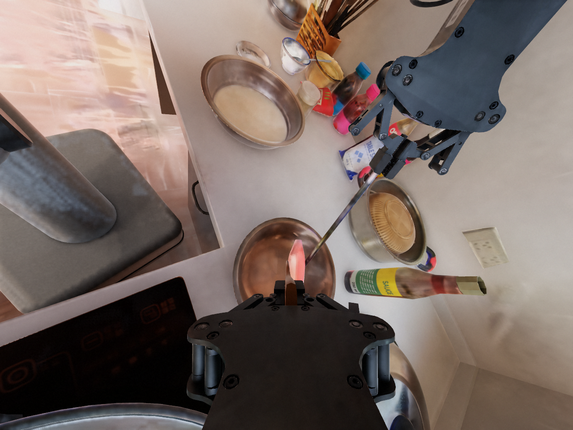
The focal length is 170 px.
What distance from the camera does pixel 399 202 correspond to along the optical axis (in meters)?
0.520

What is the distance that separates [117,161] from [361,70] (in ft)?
3.135

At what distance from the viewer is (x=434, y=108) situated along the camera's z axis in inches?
5.00

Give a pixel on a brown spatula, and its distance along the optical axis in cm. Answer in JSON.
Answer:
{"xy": [291, 295], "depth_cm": 10.8}

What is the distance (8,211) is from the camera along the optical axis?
21.24 inches

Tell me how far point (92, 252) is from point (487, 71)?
954mm

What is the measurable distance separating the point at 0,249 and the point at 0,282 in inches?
3.74

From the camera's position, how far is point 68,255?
1.869 ft

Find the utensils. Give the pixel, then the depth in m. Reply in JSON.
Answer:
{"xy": [334, 15], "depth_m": 0.578}

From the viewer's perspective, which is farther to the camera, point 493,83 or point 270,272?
point 270,272

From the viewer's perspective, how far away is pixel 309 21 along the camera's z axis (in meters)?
0.643

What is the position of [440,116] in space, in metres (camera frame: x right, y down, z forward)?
(0.113, -0.073, 0.129)

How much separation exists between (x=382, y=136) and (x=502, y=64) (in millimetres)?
72

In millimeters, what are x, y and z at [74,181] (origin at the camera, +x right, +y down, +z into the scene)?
(-633, -101, 523)

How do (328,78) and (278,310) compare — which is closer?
(278,310)

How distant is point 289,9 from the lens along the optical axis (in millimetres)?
627

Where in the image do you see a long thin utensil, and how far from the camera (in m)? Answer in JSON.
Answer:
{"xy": [320, 243], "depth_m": 0.251}

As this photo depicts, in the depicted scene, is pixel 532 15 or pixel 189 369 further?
pixel 189 369

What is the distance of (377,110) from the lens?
0.443 feet

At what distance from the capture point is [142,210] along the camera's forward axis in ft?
2.295
